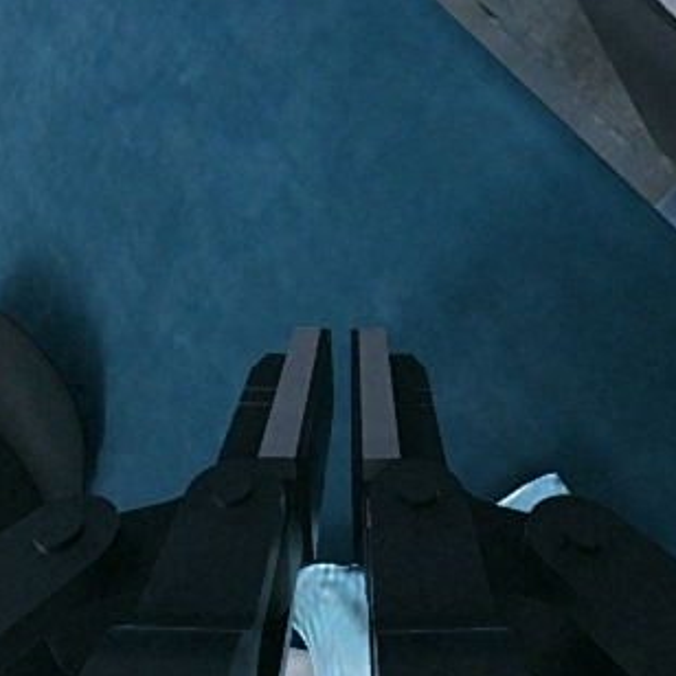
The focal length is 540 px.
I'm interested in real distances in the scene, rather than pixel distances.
How far is pixel (299, 413) located from pixel (60, 391)? Write numbers in words.
=> two hundred thirty-one millimetres
Which is the more faraway one, pixel (411, 639) or pixel (299, 413)?
=> pixel (299, 413)
How much is the distance from pixel (411, 639) to pixel (541, 508)? Write numbers in words.
=> twenty-five millimetres
in the picture how much farther away pixel (60, 391) is than pixel (189, 536)
Write numbers in words.
=> two hundred ten millimetres
Estimate how far from the lens pixel (288, 492) is. Write numbers in words.
=> seventy-four millimetres
Camera-to-pixel (420, 595) range? Write numbers in words.
=> fifty-six millimetres
